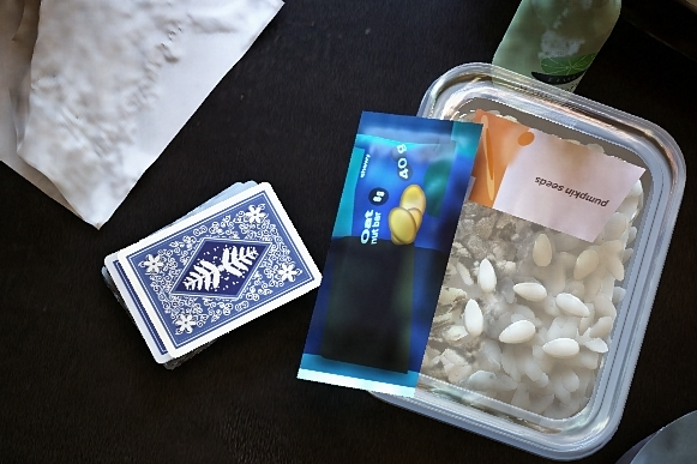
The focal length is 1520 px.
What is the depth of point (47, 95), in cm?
77.9
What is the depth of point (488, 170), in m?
0.758
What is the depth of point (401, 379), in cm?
71.5
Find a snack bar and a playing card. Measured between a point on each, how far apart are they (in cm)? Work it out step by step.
Snack bar: at (404, 197), depth: about 73.4 cm
Playing card: at (244, 251), depth: about 78.3 cm
Gap across the image: about 8.6 cm
Depth gap = 78.3 - 73.4 = 4.9 cm
Distance = sqrt(gap across the image^2 + depth gap^2) = sqrt(8.6^2 + 4.9^2) = 9.9 cm
